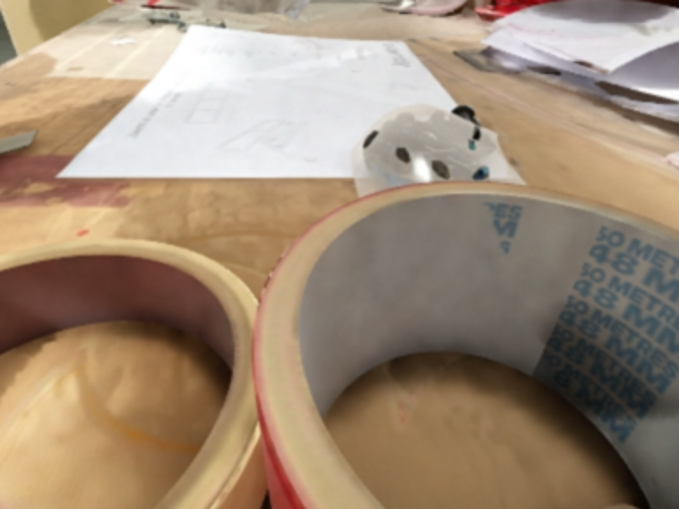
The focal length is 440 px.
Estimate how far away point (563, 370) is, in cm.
11.2
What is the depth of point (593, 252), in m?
0.095
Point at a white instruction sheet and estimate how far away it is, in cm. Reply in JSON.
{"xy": [295, 127], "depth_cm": 25.4}
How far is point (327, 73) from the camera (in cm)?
34.8
